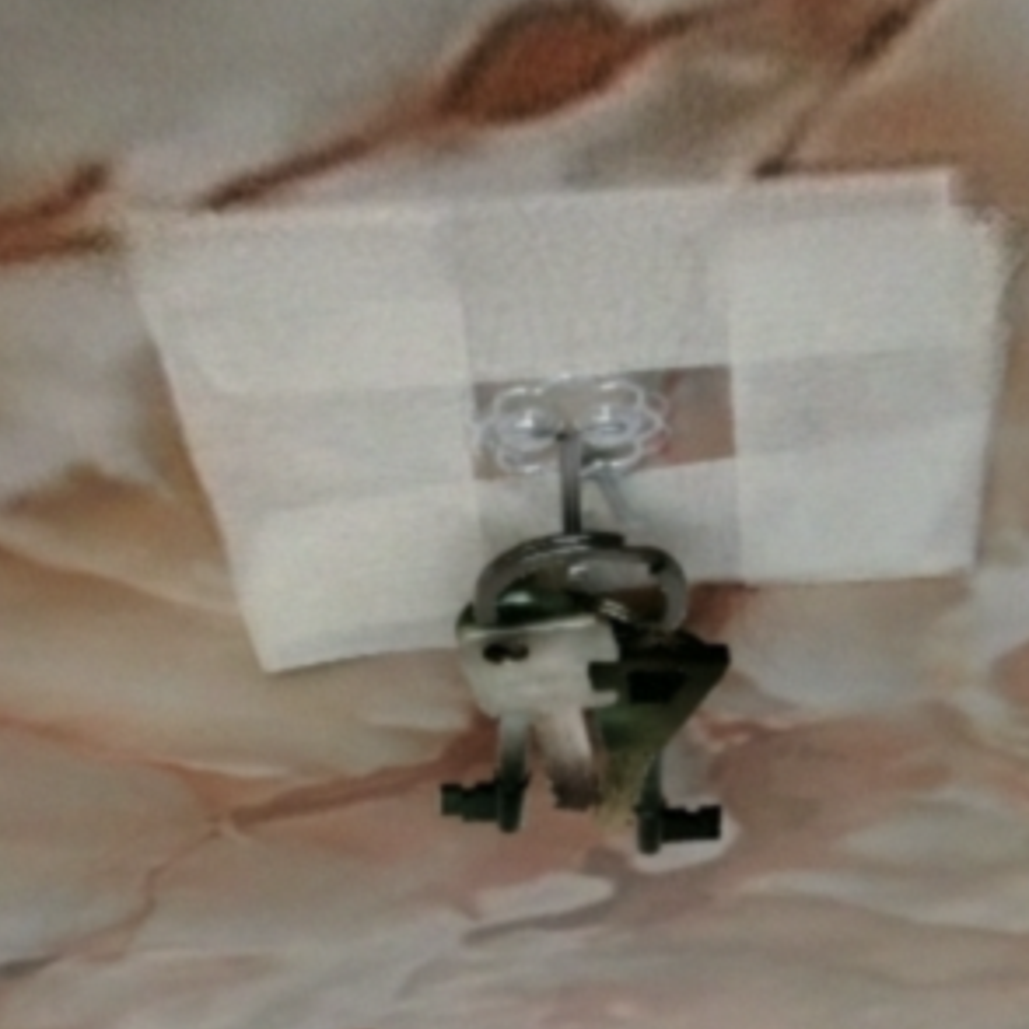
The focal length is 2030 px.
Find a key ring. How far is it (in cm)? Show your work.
Pixel: (512, 642)
Endpoints: (469, 680), (702, 700)
Apparent size = √((702 - 469)² + (700 - 680)²) = 234 px
Physical size ≈ 3.6 cm
Depth = focal length · physical size / apparent size = 2030 · 3.6 / 234 = 31.2 cm
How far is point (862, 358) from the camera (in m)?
0.256
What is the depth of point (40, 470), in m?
0.254
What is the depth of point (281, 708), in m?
0.321
